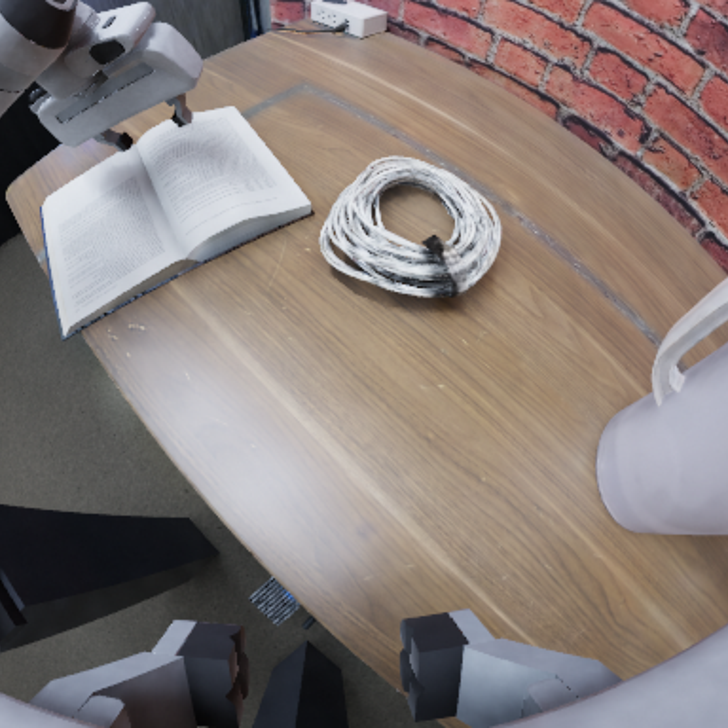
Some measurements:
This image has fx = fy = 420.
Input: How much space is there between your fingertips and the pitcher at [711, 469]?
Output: Roughly 27.9 centimetres.
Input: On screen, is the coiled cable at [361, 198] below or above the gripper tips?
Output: Above.
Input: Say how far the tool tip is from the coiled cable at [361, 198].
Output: Roughly 39.2 centimetres.
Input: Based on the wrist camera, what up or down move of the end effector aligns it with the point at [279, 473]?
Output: 0.2 centimetres up.
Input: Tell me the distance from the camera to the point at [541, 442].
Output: Roughly 35.3 centimetres.
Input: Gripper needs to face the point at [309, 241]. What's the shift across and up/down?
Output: 0.8 centimetres left / 23.4 centimetres up.
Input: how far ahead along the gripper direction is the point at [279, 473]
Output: Roughly 27.4 centimetres.
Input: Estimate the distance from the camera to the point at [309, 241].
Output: Roughly 43.2 centimetres.
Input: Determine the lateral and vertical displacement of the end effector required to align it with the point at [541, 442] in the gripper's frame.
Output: 21.2 centimetres right / 2.1 centimetres up.
